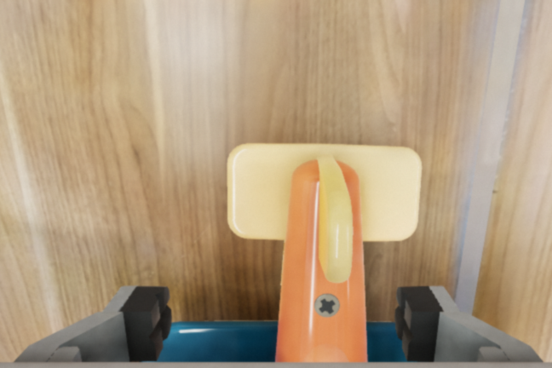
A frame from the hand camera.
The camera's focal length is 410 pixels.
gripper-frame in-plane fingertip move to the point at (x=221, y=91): Left: 5 centimeters; up: 6 centimeters.
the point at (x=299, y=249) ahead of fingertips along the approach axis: 8 centimeters.
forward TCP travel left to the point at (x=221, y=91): 18 centimeters.
